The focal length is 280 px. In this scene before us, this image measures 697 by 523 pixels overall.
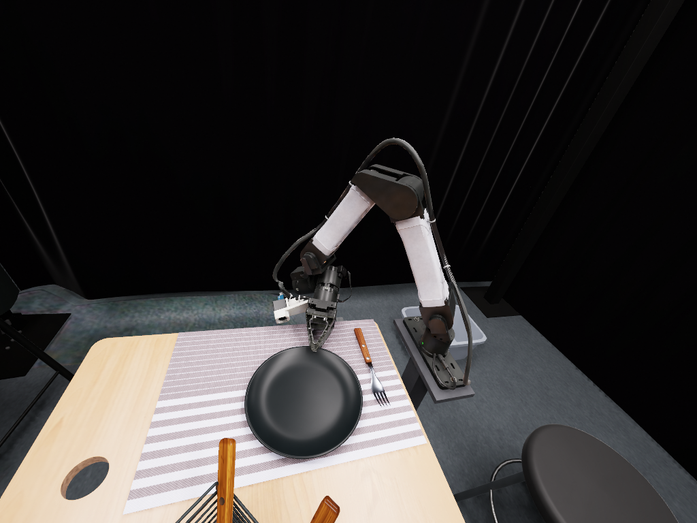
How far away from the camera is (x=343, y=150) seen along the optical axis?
1150mm

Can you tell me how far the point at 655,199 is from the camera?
1260 millimetres

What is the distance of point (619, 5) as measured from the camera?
3.812 ft

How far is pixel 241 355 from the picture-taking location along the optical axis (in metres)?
0.571

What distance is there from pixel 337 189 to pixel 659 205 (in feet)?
4.807

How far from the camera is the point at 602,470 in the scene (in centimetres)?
72.0

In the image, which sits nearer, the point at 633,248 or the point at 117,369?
the point at 117,369

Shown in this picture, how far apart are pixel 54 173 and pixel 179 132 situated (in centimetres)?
43.0

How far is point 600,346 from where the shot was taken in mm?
1470

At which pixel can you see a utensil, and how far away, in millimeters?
[228,504], 279 millimeters

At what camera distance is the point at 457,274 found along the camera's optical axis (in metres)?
1.863

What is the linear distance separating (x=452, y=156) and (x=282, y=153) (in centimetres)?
80.1

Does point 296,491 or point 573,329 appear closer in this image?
point 296,491

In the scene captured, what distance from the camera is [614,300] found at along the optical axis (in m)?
1.413

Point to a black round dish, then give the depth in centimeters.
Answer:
[290,419], 47.5 centimeters

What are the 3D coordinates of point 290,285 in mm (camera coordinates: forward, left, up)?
(1529, 322, -134)

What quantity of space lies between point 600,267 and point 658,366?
0.498 meters

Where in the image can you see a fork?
(358,334)

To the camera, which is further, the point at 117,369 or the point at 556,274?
the point at 556,274

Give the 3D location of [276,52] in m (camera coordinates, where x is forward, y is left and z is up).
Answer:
(0.905, 0.238, 0.686)
